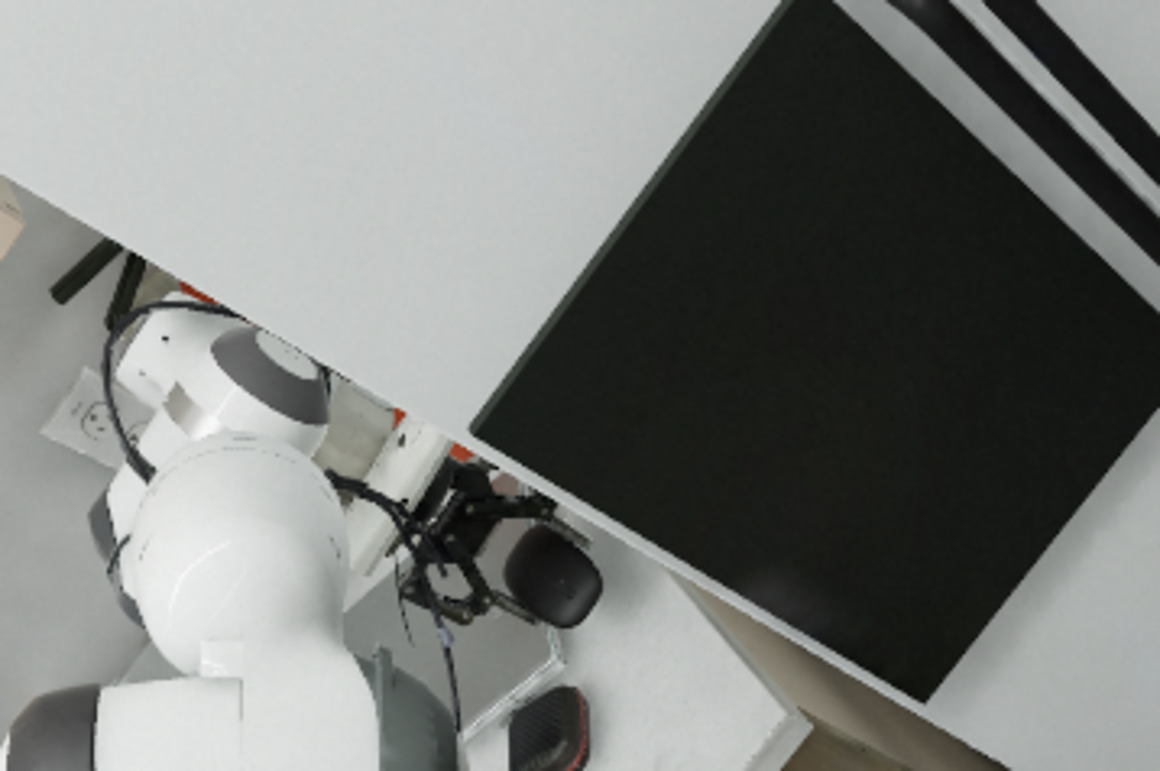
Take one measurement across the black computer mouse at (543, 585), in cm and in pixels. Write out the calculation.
True size ~ 6.0 cm
Edge pixels: (524, 605), (579, 550)
Size in pixels = sqrt((579 - 524)**2 + (605 - 550)**2) = 78 px
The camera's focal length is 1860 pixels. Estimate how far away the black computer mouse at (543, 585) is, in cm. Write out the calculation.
Distance from the camera = focal length * true size / size in pixels = 1860 * 6.0 / 78 = 143.1 cm
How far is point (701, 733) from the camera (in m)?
1.32
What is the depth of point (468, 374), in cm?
86.0
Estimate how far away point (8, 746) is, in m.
0.84
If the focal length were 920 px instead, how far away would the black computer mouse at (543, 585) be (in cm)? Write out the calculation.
Distance from the camera = focal length * true size / size in pixels = 920 * 6.0 / 78 = 70.8 cm
